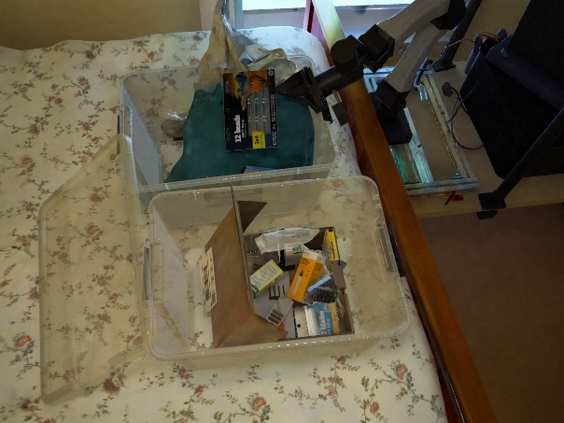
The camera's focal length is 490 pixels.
**Say the depth of the crumpled bag @ (221, 35). Answer in a sentence.**
The depth of the crumpled bag @ (221, 35) is 1.30 m.

**Would you say the surface at (510, 400) is behind the dark razor pack @ (248, 107), depth-wise, from the camera's view?**
Yes.

**Depth of the surface at (251, 163) from the viewer? Answer in a sentence.**
Relative to the camera, the surface at (251, 163) sits at a depth of 1.26 m.

**distance camera the surface at (534, 221)
Answer in a sentence.**
In this image, the depth of the surface at (534, 221) is roughly 2.35 m.

**what is distance of the surface at (187, 46) to the camera
Answer in a sentence.**
The surface at (187, 46) has a depth from the camera of 1.70 m.

**From this vantage point, how far off is the surface at (29, 334)? Answer in a sentence.**
The camera sees the surface at (29, 334) at a depth of 1.20 m.

**How far away from the viewer does the surface at (305, 310) sit? Answer in a sentence.**
The picture puts the surface at (305, 310) at a depth of 1.19 m.

